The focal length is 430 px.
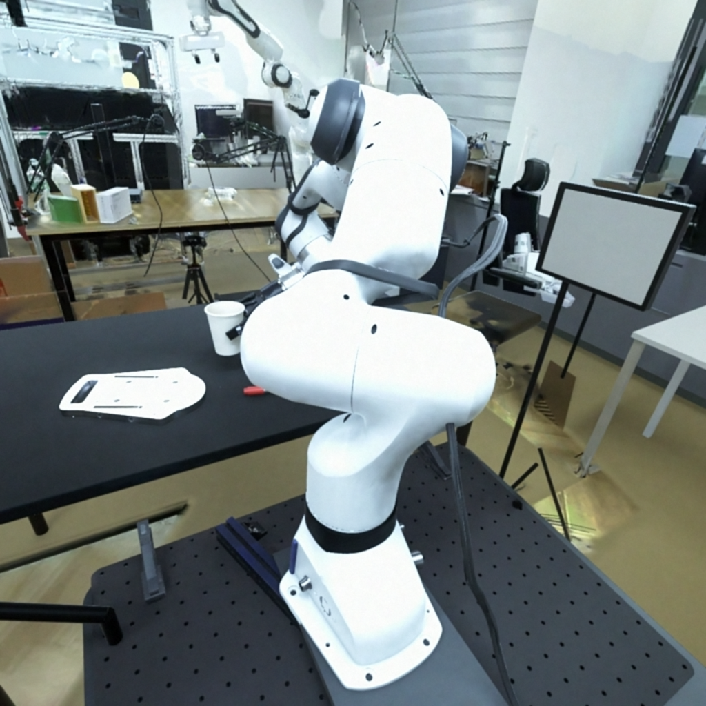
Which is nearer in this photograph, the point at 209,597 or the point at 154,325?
the point at 209,597

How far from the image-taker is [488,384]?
0.390m

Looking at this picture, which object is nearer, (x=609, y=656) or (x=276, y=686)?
(x=276, y=686)

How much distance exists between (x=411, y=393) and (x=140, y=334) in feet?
3.422

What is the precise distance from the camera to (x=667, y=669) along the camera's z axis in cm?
54.1

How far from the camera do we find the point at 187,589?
588 millimetres

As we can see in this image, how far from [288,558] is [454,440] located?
13.47 inches

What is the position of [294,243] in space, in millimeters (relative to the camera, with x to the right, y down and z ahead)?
(-124, -235, 922)

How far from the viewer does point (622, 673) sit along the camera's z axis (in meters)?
0.533

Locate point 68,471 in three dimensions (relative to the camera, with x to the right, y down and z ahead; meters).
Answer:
(-0.502, 0.209, 0.763)

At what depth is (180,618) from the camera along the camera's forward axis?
0.556 m

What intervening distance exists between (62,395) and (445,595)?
0.873 m

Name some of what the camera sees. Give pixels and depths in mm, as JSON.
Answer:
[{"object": "white cup", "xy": [216, 311], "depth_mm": 1026}, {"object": "metal plate", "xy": [182, 393], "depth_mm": 948}]

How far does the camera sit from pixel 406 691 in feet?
1.555

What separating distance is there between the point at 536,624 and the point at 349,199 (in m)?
0.593

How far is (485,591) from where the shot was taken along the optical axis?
2.010 feet

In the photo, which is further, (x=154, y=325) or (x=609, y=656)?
(x=154, y=325)

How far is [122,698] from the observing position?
480mm
